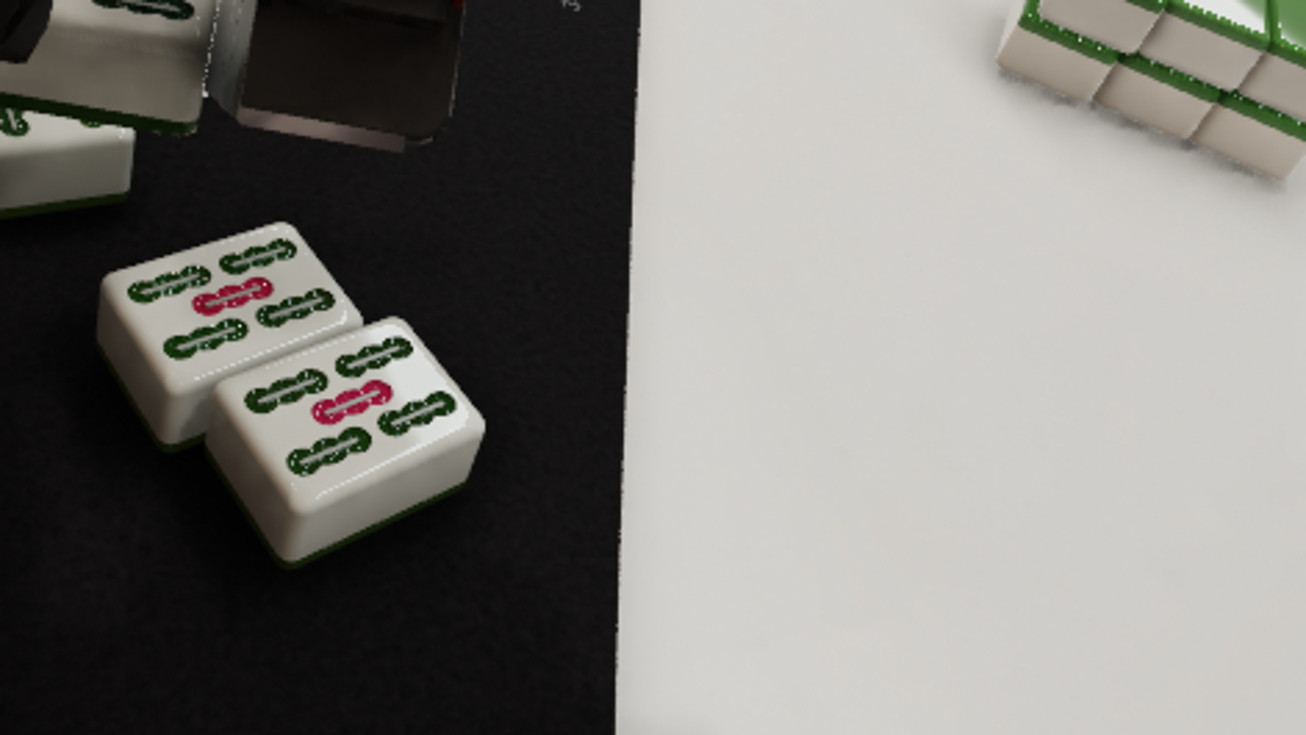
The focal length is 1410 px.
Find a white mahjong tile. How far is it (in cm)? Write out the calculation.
Location: (320, 411)
Edges: (227, 489), (454, 381)
Apparent span = √((454 − 227)² + (489 − 381)²) = 251 px
Real span ≈ 4.8 cm
Depth = focal length × real span ÷ apparent span = 1410 × 4.8 ÷ 251 = 27.0 cm
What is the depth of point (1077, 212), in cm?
42.4
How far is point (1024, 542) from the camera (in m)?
0.32
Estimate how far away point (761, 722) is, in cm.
27.0
